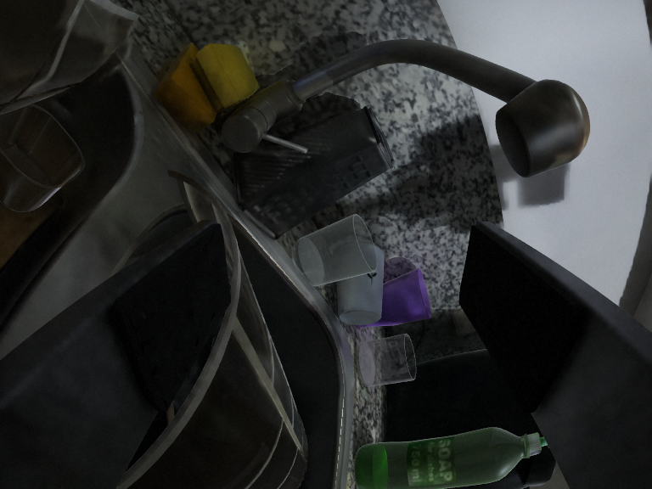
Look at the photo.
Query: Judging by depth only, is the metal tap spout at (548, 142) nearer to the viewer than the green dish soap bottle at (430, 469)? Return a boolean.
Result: true
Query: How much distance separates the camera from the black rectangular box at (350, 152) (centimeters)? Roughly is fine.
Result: About 30 cm.
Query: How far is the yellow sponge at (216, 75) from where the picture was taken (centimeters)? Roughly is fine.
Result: Around 27 cm.
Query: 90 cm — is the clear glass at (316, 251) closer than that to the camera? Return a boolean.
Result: true
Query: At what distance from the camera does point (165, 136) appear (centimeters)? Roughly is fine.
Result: 26 cm or so.
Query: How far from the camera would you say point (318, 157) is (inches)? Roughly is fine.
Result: I'd say 12 in.
